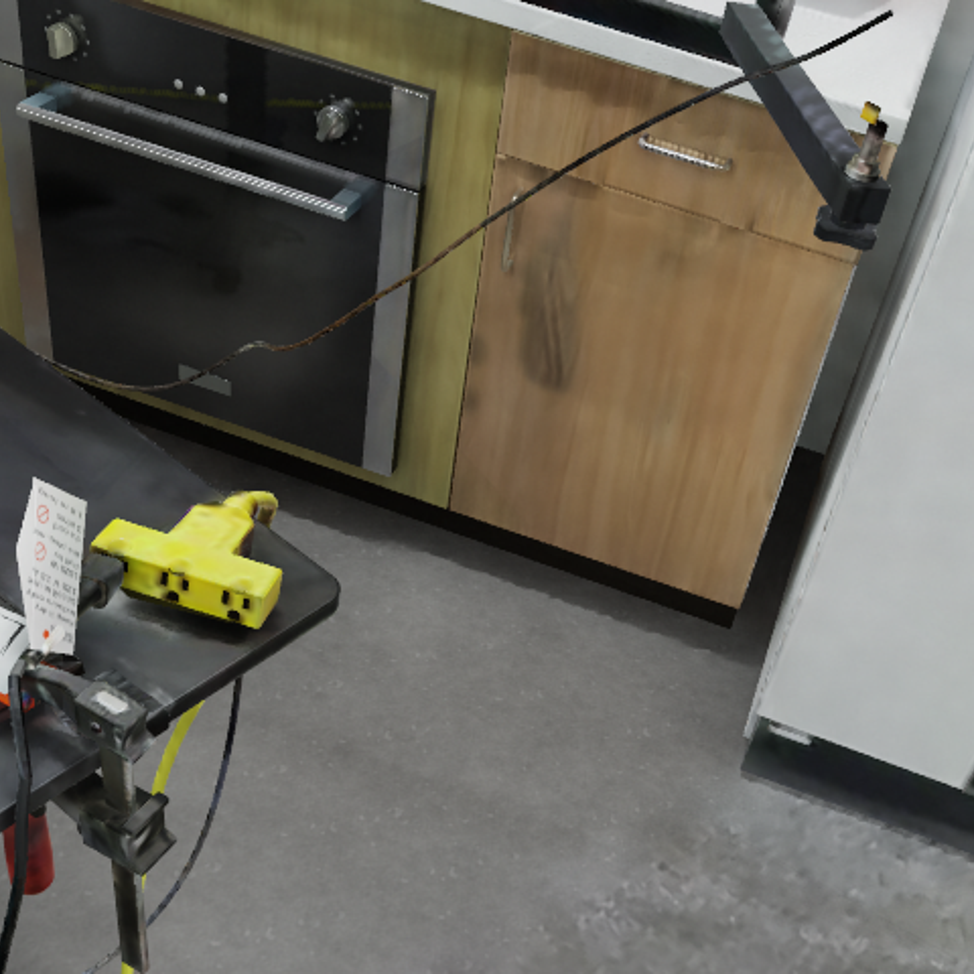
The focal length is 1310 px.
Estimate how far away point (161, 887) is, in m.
1.518
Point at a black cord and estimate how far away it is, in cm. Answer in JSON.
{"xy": [7, 936], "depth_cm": 69.8}
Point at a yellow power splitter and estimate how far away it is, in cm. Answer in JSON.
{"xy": [218, 554], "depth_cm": 79.2}
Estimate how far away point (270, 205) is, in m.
1.690
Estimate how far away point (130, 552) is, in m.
0.772
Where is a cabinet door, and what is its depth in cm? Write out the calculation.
Location: (701, 339)
Opposite edges: (472, 329), (795, 436)
Span in the image = √((795 - 472)² + (436 - 329)²) = 340 px
Real span ≈ 44.8 cm
Distance = focal length × real span / span in the image = 1310 × 44.8 / 340 = 172.6 cm
